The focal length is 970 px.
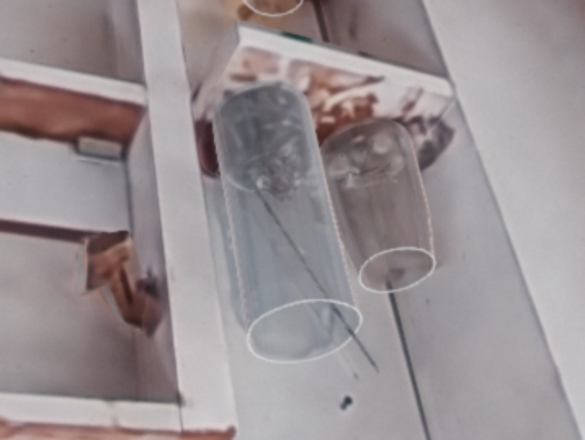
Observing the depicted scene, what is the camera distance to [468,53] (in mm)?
860

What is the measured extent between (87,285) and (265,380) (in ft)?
0.514

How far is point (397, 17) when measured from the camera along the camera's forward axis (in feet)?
3.024

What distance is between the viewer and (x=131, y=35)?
836 millimetres

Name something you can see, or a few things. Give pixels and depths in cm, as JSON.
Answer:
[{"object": "clear glass container", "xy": [273, 170], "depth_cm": 70.5}]

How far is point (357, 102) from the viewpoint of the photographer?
0.794 m

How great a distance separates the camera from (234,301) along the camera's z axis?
75.2cm

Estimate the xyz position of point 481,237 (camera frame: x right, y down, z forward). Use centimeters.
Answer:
(14.7, 1.4, 76.2)

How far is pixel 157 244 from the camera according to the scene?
2.289ft

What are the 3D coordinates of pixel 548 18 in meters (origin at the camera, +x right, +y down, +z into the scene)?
(0.247, -0.194, 0.953)

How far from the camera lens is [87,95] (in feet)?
2.464

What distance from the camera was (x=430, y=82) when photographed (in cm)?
80.7

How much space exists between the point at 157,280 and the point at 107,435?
0.449ft
